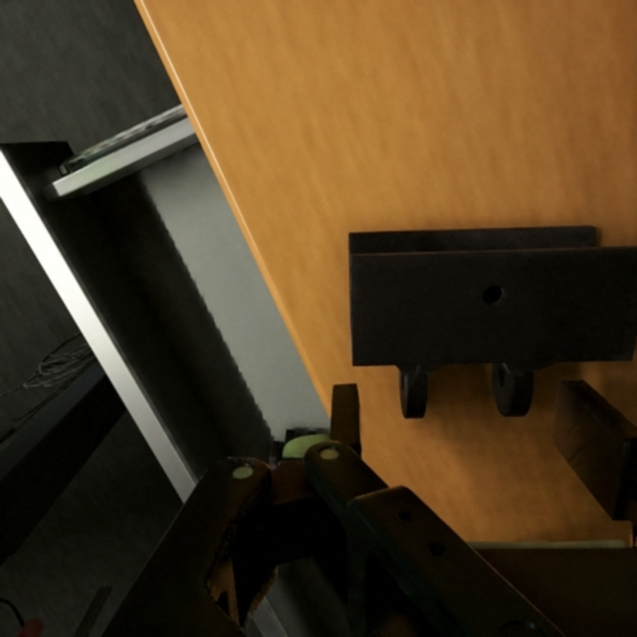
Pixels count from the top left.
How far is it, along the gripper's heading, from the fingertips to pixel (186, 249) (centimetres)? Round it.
Something like 27 centimetres.
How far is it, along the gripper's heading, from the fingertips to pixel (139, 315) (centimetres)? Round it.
Something like 24 centimetres.
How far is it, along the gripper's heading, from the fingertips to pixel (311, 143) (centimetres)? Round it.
Something like 2 centimetres.
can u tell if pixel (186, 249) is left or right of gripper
left
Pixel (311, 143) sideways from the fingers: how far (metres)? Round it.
Roughly 0.04 metres left.
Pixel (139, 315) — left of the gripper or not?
yep
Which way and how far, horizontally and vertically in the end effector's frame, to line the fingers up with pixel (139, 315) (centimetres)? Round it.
Go 18 centimetres left and 5 centimetres down.
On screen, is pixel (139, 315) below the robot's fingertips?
Nope.
